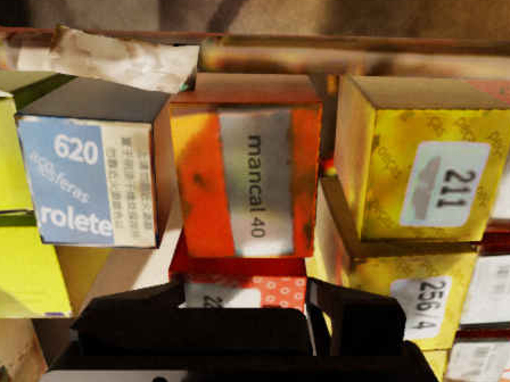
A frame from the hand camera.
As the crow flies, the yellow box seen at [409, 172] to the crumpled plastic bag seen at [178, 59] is 3.8 in.
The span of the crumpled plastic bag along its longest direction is 2.2 in.
